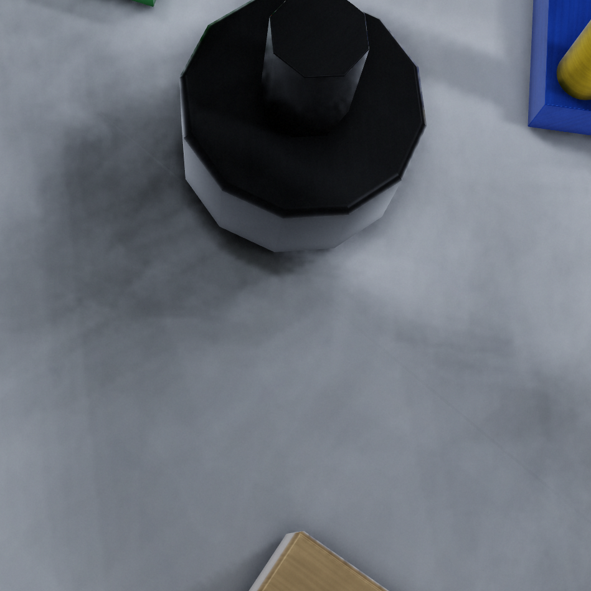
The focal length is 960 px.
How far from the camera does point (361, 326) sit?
24.5 centimetres

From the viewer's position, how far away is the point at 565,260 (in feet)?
0.836

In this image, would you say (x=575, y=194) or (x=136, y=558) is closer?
(x=136, y=558)

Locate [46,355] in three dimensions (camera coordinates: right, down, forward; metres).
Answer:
(-0.061, 0.015, 0.236)

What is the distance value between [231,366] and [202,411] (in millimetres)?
13

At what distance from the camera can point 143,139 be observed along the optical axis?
0.828 ft

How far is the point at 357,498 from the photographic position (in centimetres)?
23.4

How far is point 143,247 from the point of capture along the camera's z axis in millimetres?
245

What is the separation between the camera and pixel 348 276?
248 mm

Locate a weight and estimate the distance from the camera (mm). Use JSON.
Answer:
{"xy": [288, 156], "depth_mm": 222}

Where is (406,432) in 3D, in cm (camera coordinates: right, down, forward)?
(2.8, 3.4, 23.9)

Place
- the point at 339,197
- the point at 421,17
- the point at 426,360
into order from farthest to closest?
the point at 421,17, the point at 426,360, the point at 339,197

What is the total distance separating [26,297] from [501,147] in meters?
0.132

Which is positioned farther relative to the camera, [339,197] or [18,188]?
[18,188]

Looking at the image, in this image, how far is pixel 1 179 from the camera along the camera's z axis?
24.6 cm

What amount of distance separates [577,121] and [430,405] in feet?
0.284

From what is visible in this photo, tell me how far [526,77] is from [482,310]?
69 millimetres

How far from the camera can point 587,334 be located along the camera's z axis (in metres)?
0.250
